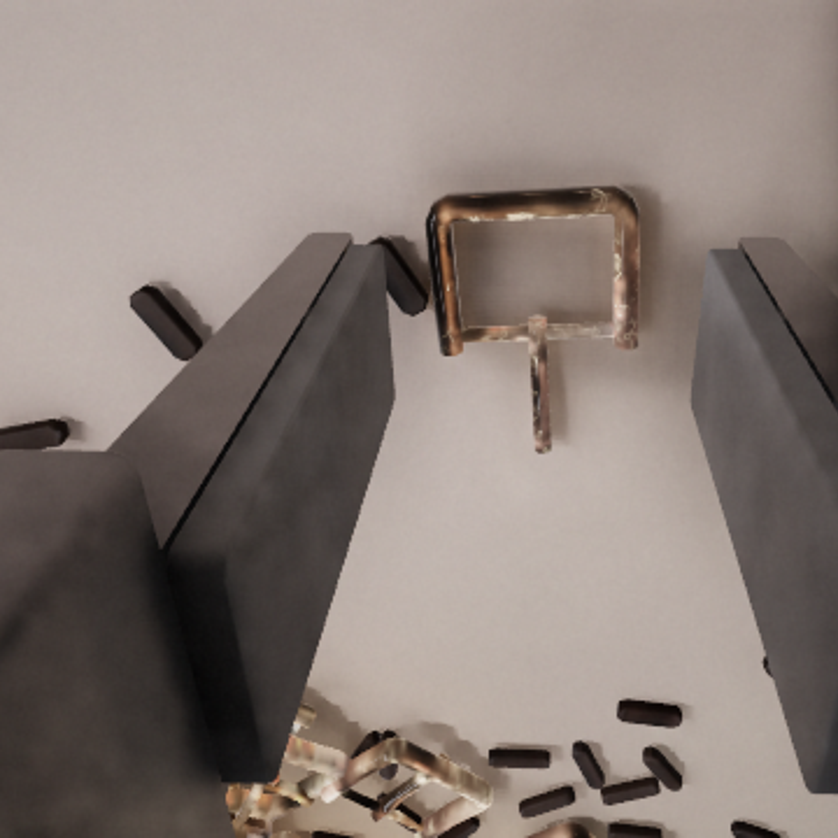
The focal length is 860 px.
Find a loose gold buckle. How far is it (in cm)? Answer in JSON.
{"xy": [627, 331], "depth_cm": 10.0}
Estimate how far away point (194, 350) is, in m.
0.105
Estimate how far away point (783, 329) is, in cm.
6.6
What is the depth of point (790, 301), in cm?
7.0
